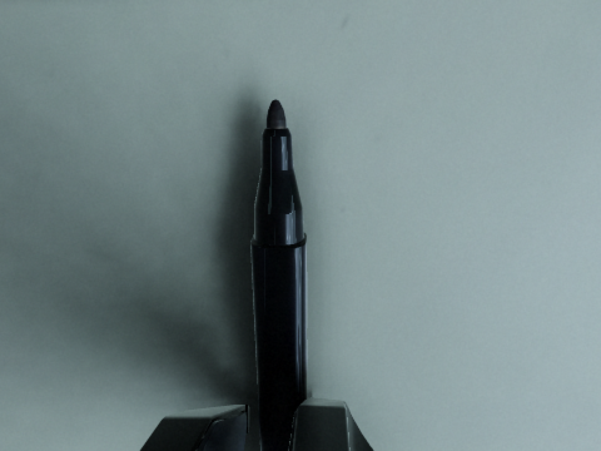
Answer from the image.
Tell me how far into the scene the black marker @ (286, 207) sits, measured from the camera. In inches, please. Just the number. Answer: 2.7
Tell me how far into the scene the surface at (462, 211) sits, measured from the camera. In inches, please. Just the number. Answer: 3.0
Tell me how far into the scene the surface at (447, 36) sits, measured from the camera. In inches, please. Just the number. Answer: 2.7
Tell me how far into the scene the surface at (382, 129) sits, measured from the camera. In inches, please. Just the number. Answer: 2.9
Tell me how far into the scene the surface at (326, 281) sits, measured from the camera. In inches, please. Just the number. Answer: 3.2
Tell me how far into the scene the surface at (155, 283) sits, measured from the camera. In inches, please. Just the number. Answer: 3.3
